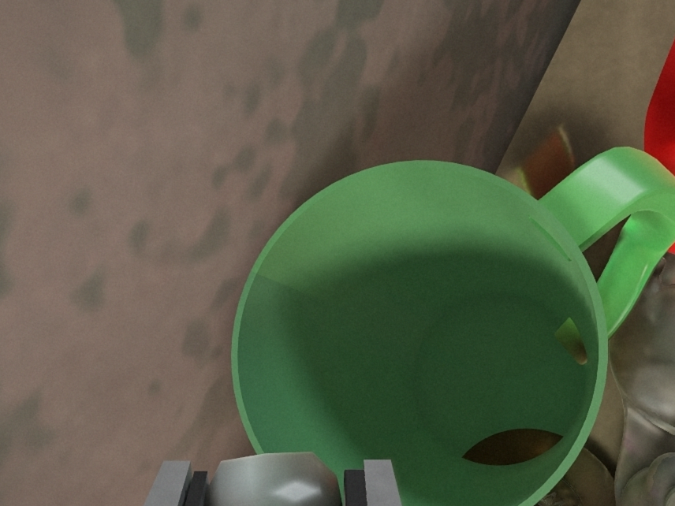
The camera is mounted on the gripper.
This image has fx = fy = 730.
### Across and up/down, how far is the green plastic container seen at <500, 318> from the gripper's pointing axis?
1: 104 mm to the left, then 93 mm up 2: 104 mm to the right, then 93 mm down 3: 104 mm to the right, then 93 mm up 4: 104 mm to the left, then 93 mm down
2

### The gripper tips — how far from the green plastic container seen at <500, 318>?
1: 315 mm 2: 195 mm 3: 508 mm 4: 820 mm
1

